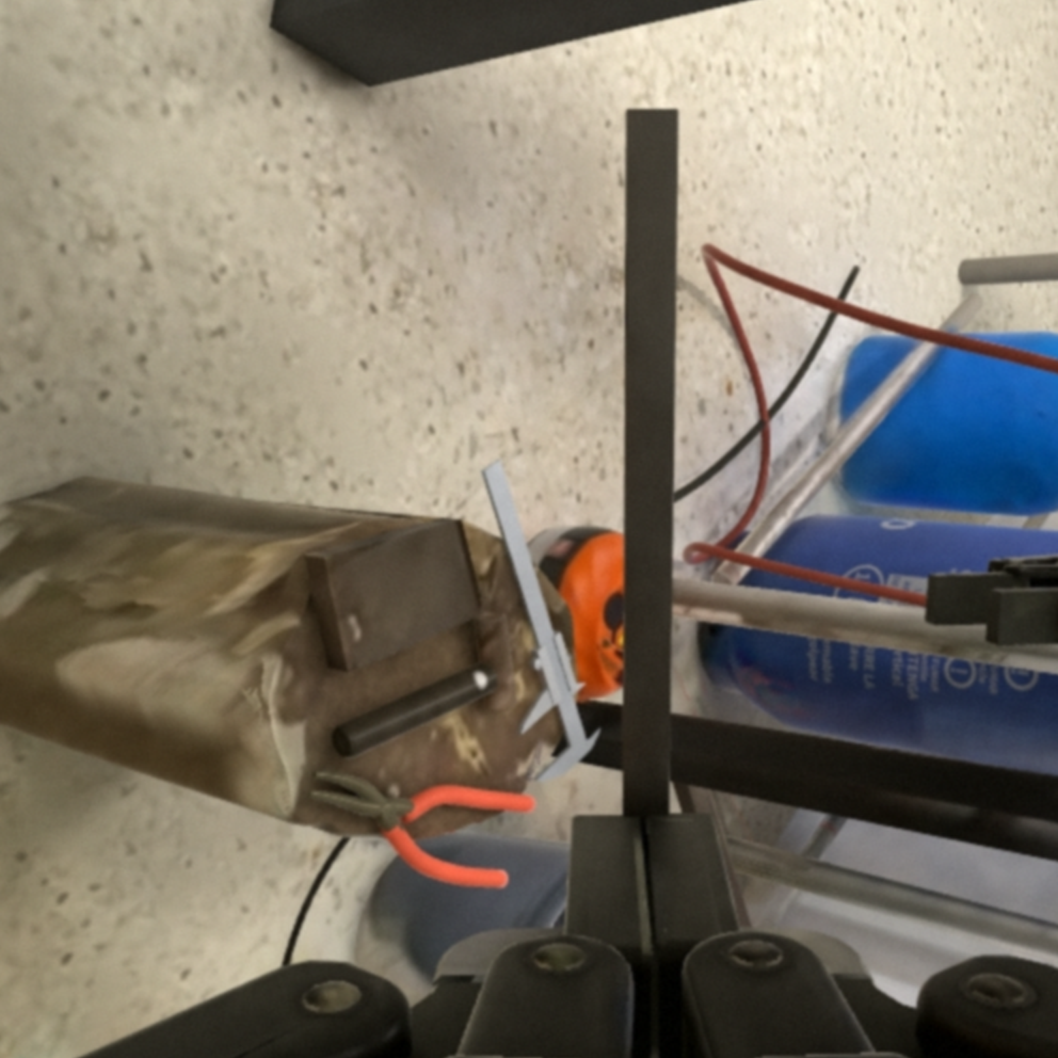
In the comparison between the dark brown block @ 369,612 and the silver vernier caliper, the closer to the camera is the dark brown block.
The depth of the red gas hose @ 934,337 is 118 centimeters.
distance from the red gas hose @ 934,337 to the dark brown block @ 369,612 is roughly 73 centimeters
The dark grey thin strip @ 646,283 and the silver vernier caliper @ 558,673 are 71 centimeters apart.
